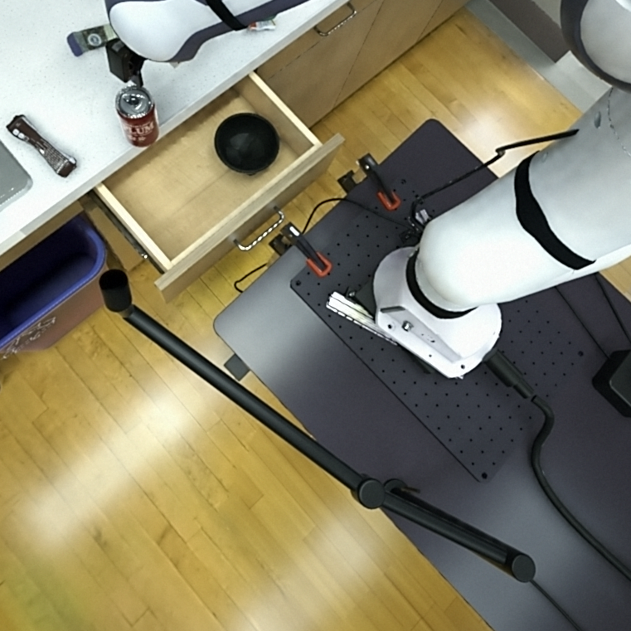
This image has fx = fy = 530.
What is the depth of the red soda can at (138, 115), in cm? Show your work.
Physical size ≈ 5.8 cm
Edges: (119, 120), (156, 111)
Size in pixels = √((156 − 119)² + (120 − 111)²) = 38 px
Depth = focal length × physical size ÷ size in pixels = 530 × 5.8 ÷ 38 = 80.9 cm
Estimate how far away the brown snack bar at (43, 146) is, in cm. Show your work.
Physical size ≈ 12.6 cm
Edges: (12, 119), (72, 171)
Size in pixels = √((72 − 12)² + (171 − 119)²) = 79 px
Depth = focal length × physical size ÷ size in pixels = 530 × 12.6 ÷ 79 = 84.5 cm
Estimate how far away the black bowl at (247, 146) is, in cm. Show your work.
Physical size ≈ 12.3 cm
Edges: (218, 157), (274, 128)
Size in pixels = √((274 − 218)² + (157 − 128)²) = 63 px
Depth = focal length × physical size ÷ size in pixels = 530 × 12.3 ÷ 63 = 103.5 cm
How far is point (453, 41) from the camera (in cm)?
203.4
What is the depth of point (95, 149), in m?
0.853
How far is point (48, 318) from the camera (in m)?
1.237
